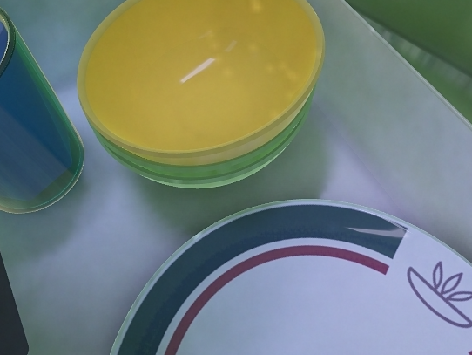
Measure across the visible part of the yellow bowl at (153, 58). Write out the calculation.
Actual span ≈ 11.7 cm
Opposite edges: (78, 99), (324, 37)
Span in the image = √((324 - 78)² + (99 - 37)²) = 254 px
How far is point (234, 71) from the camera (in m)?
0.24
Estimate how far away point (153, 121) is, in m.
0.22
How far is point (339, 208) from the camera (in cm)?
20.3
